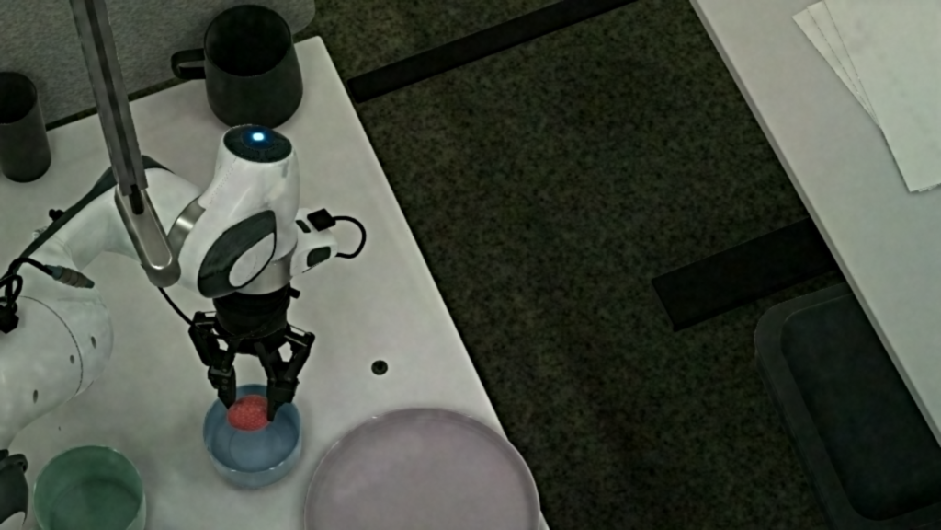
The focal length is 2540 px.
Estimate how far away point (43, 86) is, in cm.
308.5
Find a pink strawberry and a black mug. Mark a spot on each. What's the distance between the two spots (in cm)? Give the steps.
Pink strawberry: pixel (248, 409), depth ≈ 280.7 cm
Black mug: pixel (243, 75), depth ≈ 318.8 cm
Offset in the image plane ≈ 39.8 cm
Depth offset = 318.8 - 280.7 = 38.1 cm
Total distance = √(offset in the image plane² + depth offset²) = √(39.8² + 38.1²) = 55.1 cm
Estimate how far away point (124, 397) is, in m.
2.989
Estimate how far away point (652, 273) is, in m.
3.714
